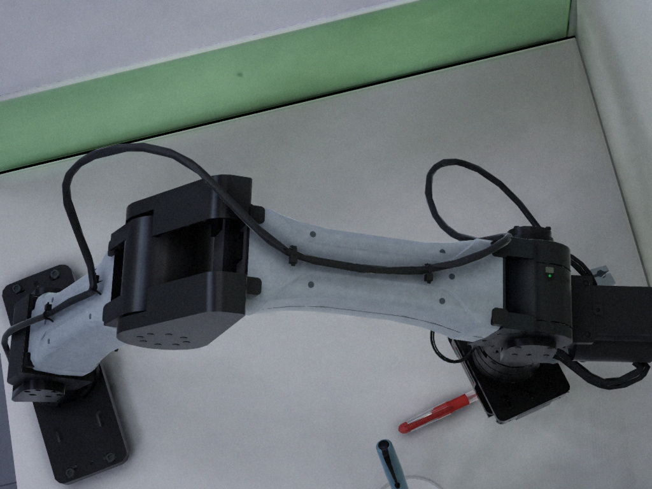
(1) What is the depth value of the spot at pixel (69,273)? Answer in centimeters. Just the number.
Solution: 126.6
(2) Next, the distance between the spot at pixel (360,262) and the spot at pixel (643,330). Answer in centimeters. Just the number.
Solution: 22.9
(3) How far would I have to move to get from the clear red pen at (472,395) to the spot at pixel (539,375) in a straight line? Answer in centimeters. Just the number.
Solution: 12.3
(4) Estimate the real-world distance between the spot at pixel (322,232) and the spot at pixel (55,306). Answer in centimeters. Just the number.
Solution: 27.7
